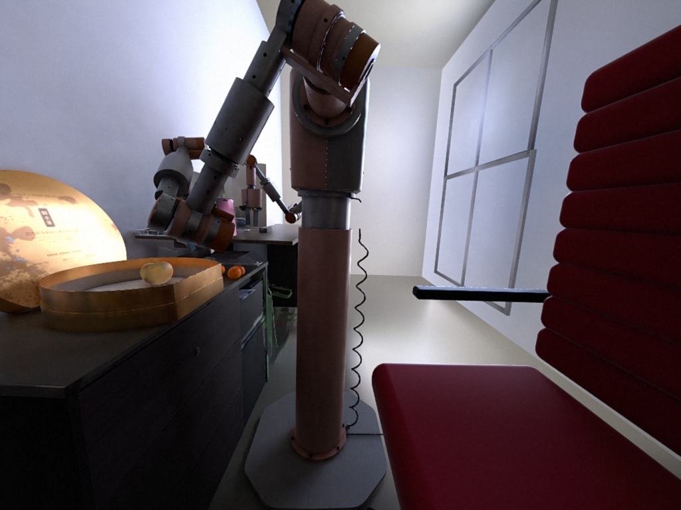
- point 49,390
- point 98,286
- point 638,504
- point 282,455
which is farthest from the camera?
point 282,455

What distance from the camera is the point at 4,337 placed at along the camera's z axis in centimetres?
43.9

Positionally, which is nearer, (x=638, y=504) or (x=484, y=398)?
(x=638, y=504)

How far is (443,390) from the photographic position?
0.58m

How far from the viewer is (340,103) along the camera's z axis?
523mm

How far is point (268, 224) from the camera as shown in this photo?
70.21 inches

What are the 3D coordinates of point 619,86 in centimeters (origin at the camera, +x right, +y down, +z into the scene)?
(58.6, -35.4, 52.3)

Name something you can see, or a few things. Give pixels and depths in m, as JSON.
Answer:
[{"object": "apple", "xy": [149, 271], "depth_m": 0.682}]

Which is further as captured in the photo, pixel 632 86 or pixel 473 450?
pixel 632 86

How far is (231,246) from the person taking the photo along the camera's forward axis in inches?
55.87

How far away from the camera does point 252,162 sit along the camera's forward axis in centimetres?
115.5

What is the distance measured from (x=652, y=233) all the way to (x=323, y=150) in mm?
696

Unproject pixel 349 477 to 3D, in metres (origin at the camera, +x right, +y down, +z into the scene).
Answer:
(0.029, 0.719, 0.805)

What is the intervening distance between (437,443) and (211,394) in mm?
601

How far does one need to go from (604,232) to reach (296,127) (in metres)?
0.75

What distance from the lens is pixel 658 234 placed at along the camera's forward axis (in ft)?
1.52

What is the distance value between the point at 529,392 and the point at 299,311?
640 millimetres

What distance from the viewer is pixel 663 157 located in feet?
1.47
